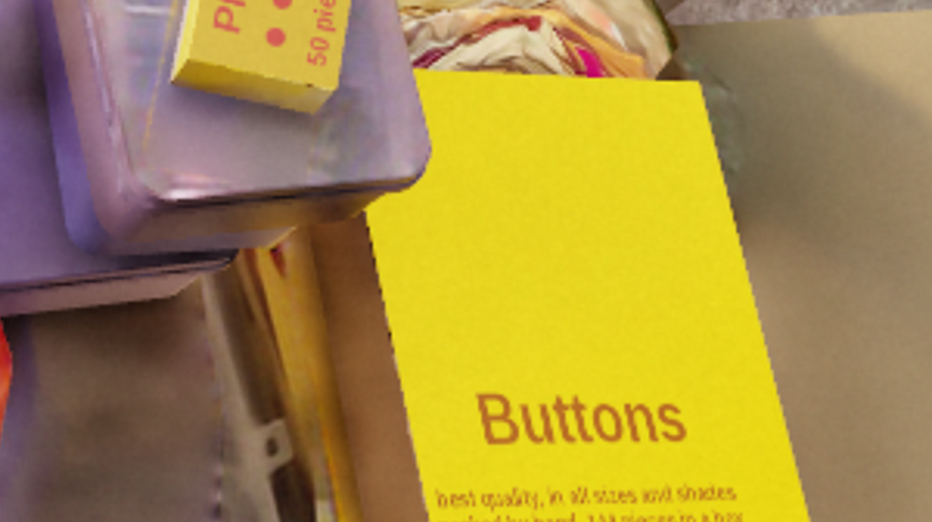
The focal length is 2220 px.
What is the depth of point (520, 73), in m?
1.156
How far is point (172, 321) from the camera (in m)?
1.098
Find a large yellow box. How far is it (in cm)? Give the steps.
Pixel: (464, 358)
Edges: (338, 388), (754, 309)
Size in pixels = √((754 − 338)² + (388 − 309)²) = 423 px
True size ≈ 22.0 cm
Distance = focal length × true size / size in pixels = 2220 × 22.0 / 423 = 115.5 cm
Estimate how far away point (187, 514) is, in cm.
106.3
